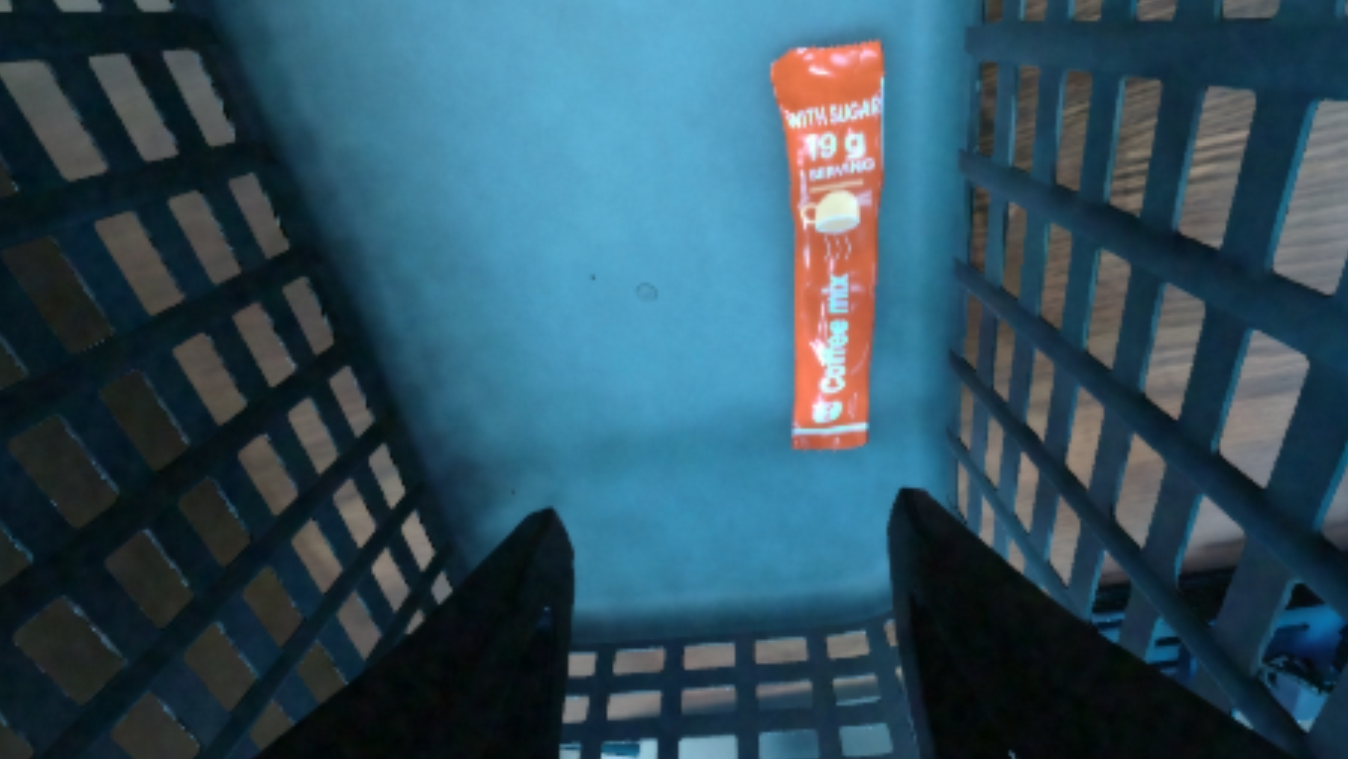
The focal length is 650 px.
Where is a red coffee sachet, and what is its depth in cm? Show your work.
Position in the image: (828, 367)
Edges: (826, 51), (849, 448)
Size in the image = √((849 − 826)² + (448 − 51)²) = 398 px
Actual size ≈ 15.1 cm
Depth = focal length × actual size ÷ size in the image = 650 × 15.1 ÷ 398 = 24.7 cm
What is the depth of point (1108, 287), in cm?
27.4
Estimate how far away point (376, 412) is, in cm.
26.1
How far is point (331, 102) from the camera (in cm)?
22.2
